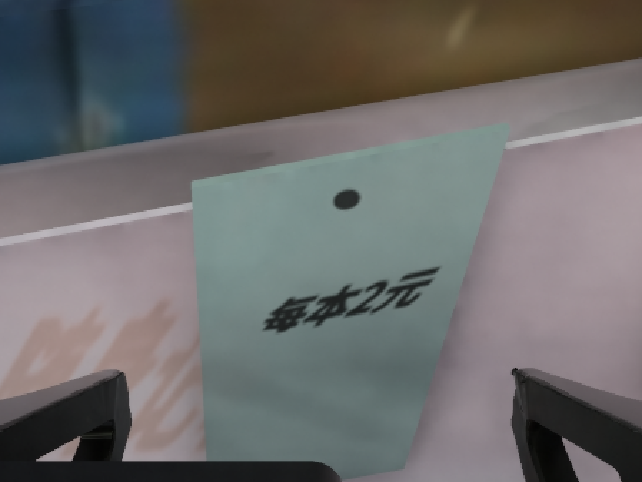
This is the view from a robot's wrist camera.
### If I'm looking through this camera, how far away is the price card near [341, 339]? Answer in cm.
~19.1 cm

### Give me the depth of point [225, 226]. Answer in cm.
~15.6 cm

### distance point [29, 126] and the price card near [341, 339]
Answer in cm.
~9.7 cm

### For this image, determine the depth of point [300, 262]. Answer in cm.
~16.8 cm

